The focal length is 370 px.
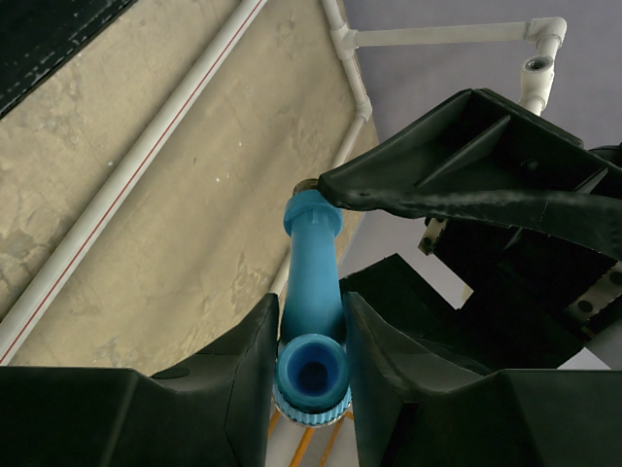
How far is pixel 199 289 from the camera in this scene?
0.577m

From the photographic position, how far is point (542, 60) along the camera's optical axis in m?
0.492

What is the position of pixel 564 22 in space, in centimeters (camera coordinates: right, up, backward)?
(37.3, 31.0, -54.9)

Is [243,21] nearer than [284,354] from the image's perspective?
No

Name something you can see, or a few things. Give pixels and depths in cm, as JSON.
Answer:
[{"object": "blue water faucet", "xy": [308, 367], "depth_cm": 12.0}]

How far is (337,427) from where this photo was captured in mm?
746

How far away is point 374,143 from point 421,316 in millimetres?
865

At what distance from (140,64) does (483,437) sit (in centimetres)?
49.7

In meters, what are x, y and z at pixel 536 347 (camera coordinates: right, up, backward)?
(0.110, -0.056, -0.182)

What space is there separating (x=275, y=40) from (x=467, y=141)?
1.769 ft

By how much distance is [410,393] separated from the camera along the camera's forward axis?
0.063 m

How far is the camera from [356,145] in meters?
0.925

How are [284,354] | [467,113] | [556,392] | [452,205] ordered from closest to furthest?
[556,392]
[284,354]
[452,205]
[467,113]

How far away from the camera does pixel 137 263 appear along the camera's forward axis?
1.567ft

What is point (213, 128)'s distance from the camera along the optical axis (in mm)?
539

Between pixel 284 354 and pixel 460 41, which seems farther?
pixel 460 41

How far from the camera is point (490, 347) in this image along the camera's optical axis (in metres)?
0.199

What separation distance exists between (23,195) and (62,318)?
0.142 m
